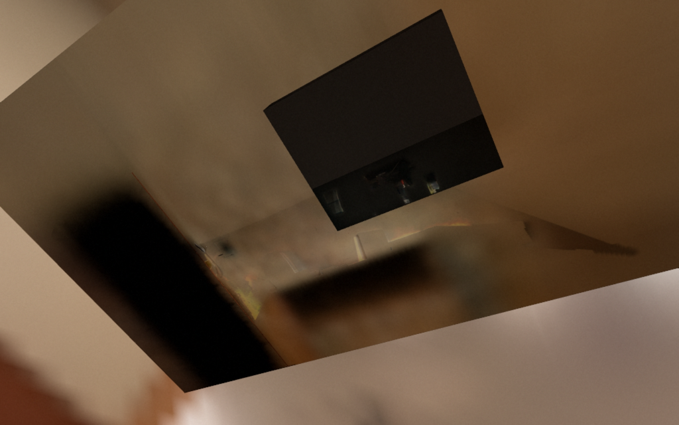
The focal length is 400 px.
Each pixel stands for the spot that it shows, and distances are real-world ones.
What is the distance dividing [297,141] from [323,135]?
15.0cm

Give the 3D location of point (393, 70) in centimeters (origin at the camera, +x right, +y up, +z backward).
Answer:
(25.8, 67.9, -193.2)

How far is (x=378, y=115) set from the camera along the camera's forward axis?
2.052 meters

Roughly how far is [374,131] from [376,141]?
5.2cm

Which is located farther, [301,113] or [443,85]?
[301,113]

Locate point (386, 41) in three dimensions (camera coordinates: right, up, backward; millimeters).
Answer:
(221, 794, -1883)

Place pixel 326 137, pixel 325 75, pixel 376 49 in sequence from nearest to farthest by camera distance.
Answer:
pixel 376 49
pixel 325 75
pixel 326 137

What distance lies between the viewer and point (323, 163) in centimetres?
223.8

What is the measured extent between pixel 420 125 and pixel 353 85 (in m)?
0.388

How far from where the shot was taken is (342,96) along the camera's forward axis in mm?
2036

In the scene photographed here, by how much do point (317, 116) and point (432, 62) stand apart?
2.043 ft

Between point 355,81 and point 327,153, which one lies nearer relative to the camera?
point 355,81

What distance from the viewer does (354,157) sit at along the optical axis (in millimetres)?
2188

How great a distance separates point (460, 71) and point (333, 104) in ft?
2.059

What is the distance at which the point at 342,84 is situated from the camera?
2.006 meters

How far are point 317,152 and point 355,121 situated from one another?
27.6 centimetres

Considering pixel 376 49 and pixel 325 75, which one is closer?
pixel 376 49

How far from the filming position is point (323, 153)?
2.207 meters

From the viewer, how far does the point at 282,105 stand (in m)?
2.110

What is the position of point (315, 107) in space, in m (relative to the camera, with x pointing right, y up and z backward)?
(-0.121, 0.539, -2.087)

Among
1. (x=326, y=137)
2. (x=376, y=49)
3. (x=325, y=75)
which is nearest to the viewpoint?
(x=376, y=49)

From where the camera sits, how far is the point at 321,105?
81.72 inches

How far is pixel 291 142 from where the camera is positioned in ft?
7.240
